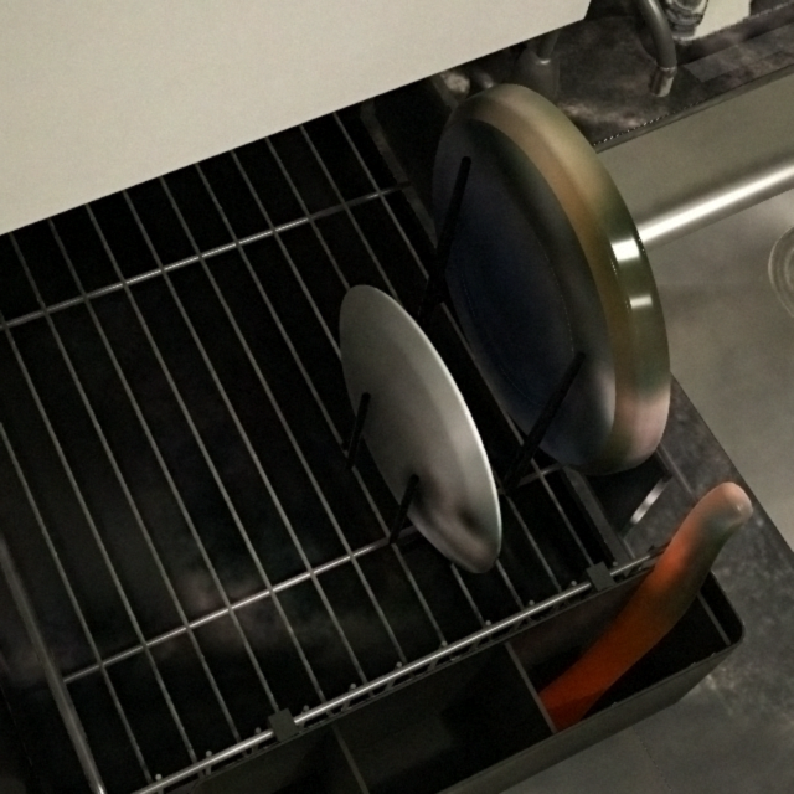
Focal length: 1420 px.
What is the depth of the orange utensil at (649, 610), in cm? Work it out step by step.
Physical size ≈ 2.4 cm
Opposite edges: (632, 596), (671, 628)
Size in pixels = √((671 - 632)² + (628 - 596)²) = 50 px
Distance from the camera = focal length × physical size / size in pixels = 1420 × 2.4 / 50 = 68.2 cm
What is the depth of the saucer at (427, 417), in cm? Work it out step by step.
Physical size ≈ 15.6 cm
Opposite edges: (349, 290), (488, 569)
Size in pixels = √((488 - 349)² + (569 - 290)²) = 312 px
Distance from the camera = focal length × physical size / size in pixels = 1420 × 15.6 / 312 = 71.0 cm
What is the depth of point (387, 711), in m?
0.68
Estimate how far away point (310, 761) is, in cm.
69.3
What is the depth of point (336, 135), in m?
0.95
